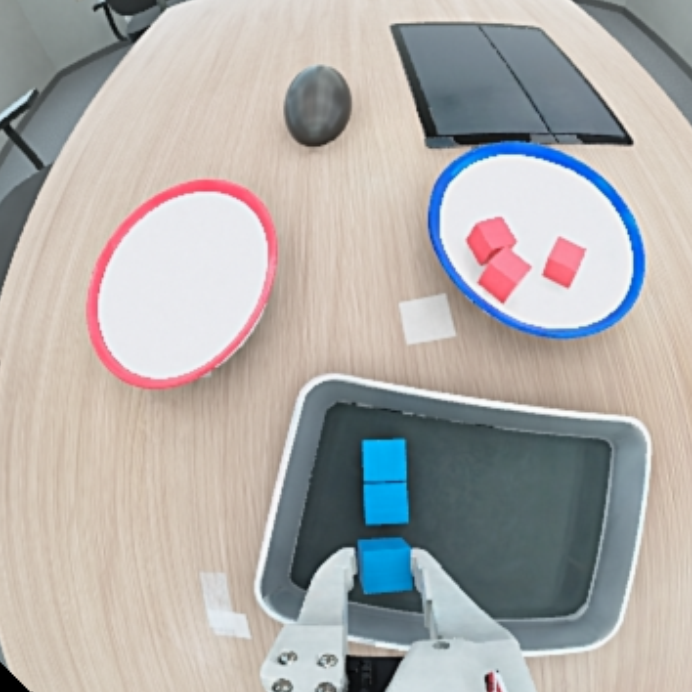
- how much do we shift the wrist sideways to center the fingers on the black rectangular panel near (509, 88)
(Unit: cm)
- right by 12.4 cm
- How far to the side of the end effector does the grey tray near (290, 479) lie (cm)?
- left by 4.2 cm
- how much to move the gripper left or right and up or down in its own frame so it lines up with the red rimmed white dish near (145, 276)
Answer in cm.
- left by 16.9 cm; up by 12.7 cm
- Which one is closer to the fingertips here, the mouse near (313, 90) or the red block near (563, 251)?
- the red block
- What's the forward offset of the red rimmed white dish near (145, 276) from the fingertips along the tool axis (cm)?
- 9.0 cm
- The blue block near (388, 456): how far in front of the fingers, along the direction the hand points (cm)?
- 3.0 cm
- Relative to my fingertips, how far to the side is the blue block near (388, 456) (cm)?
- right by 0.6 cm
